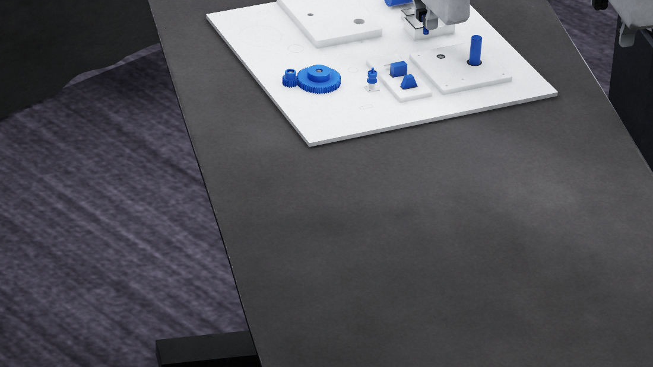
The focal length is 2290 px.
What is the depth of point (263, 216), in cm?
295.0
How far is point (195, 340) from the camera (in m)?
3.902
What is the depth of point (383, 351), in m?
2.715
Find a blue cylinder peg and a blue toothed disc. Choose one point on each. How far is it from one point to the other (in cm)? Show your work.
Blue cylinder peg: at (474, 57), depth ≈ 326.2 cm
Blue toothed disc: at (320, 82), depth ≈ 320.7 cm
Difference in the image plane ≈ 22.2 cm
Depth difference = 326.2 − 320.7 = 5.5 cm
Straight-line distance = √(difference in the image plane² + depth difference²) = √(22.2² + 5.5²) = 22.9 cm
